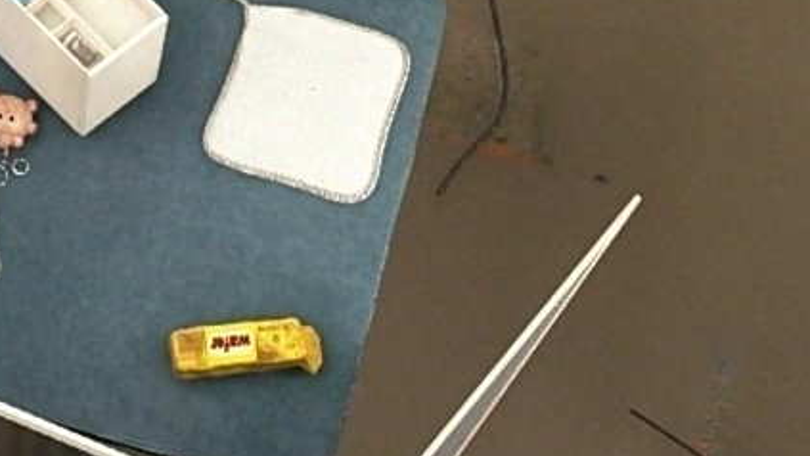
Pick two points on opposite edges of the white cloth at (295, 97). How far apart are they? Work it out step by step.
Physical span ≈ 23.6 cm
Edges: (271, 179), (320, 13)
Span in pixels = √((320 - 271)² + (179 - 13)²) = 173 px
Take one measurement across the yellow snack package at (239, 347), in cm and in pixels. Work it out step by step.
Physical span ≈ 18.9 cm
Edges: (170, 351), (319, 344)
Span in pixels = √((319 - 170)² + (351 - 344)²) = 149 px
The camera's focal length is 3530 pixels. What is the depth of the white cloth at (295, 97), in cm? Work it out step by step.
Depth = focal length · physical span / span in pixels = 3530 · 23.6 / 173 = 481.5 cm
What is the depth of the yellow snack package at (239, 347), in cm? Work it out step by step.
Depth = focal length · physical span / span in pixels = 3530 · 18.9 / 149 = 447.8 cm
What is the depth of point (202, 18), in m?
4.61
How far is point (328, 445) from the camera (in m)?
4.43
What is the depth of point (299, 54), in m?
4.60
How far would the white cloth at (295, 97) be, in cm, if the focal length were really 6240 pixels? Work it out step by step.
Depth = focal length · physical span / span in pixels = 6240 · 23.6 / 173 = 851.2 cm
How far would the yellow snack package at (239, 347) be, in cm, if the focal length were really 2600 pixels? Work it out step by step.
Depth = focal length · physical span / span in pixels = 2600 · 18.9 / 149 = 329.8 cm
